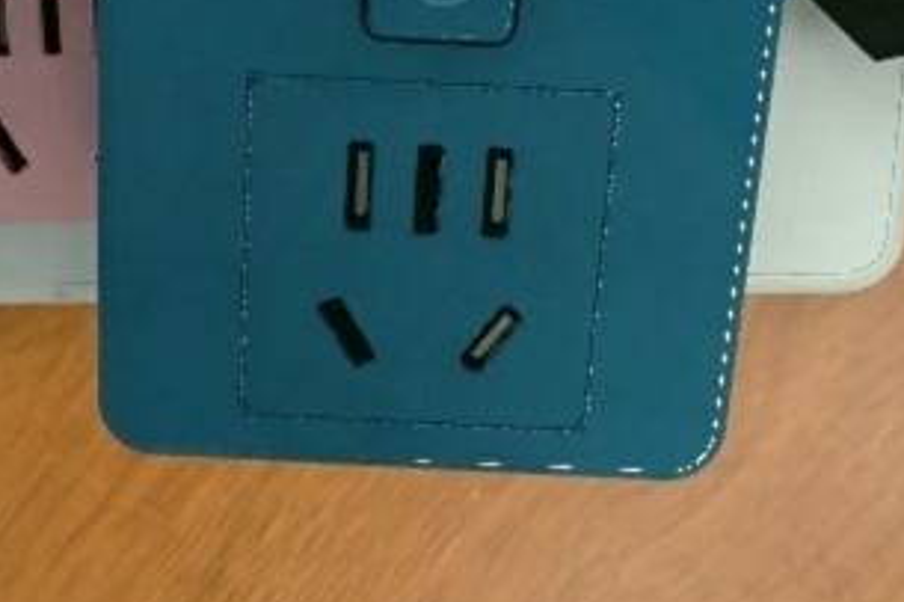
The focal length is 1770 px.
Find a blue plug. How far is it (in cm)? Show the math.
Pixel: (395, 43)
Edges: (98, 121), (761, 157)
Size in the image = sqrt((761 - 98)^2 + (157 - 121)^2) = 664 px
Actual size: about 6.0 cm
Depth = focal length * actual size / size in the image = 1770 * 6.0 / 664 = 16.0 cm
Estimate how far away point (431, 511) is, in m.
0.268
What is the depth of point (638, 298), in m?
0.165
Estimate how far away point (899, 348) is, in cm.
25.9
